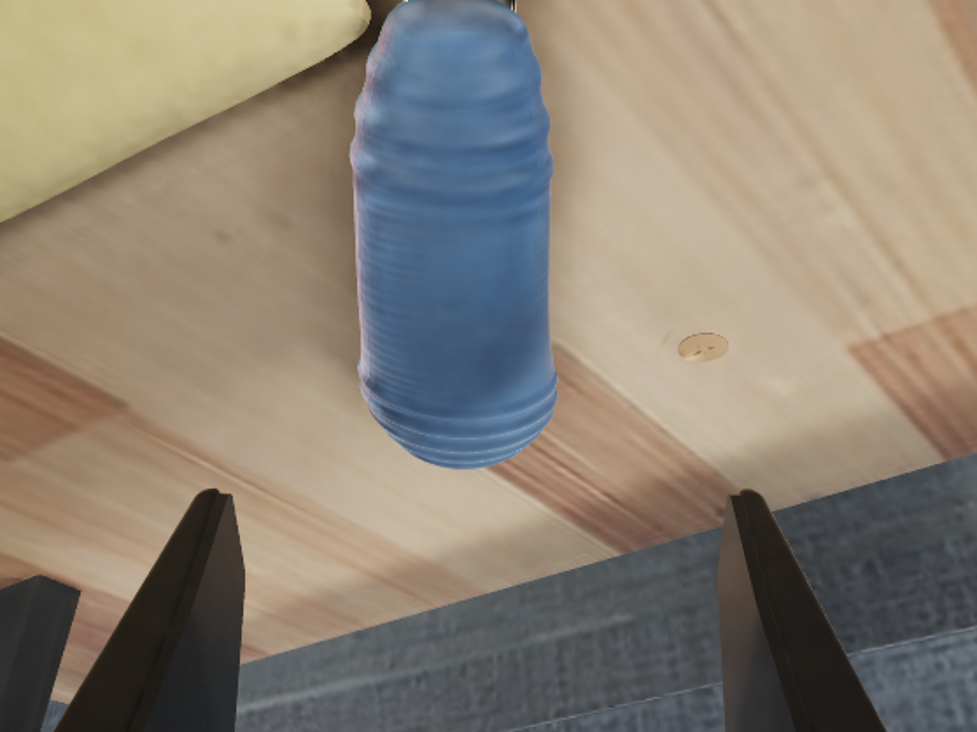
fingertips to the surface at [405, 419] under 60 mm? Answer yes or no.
Yes.

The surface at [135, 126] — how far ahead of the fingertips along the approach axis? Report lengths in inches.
0.9 in.

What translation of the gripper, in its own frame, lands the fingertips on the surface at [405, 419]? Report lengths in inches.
0.4 in to the left, 0.5 in down, 1.2 in forward.

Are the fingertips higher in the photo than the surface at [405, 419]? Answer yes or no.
No.

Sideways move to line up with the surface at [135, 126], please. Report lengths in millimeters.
34 mm to the left.

